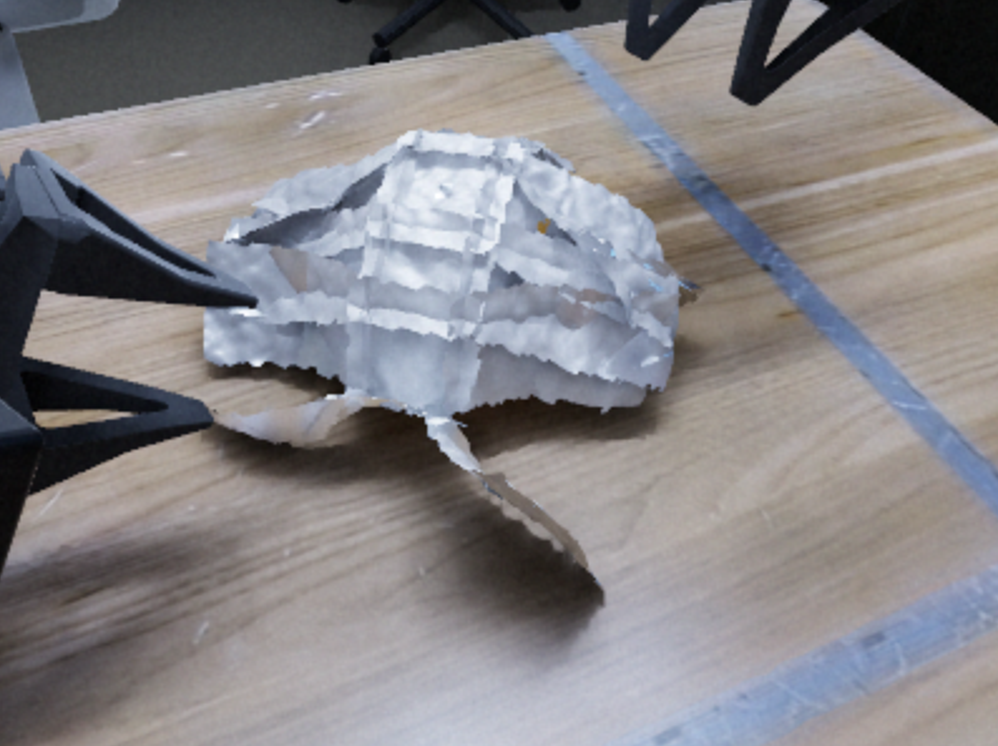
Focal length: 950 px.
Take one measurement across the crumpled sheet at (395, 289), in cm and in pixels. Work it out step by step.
Physical size ≈ 21.2 cm
Edge pixels: (231, 220), (645, 396)
Size in pixels = sqrt((645 - 231)^2 + (396 - 220)^2) = 450 px
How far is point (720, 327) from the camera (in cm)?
46.8
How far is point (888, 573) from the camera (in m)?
0.373
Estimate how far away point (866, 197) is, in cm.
55.0
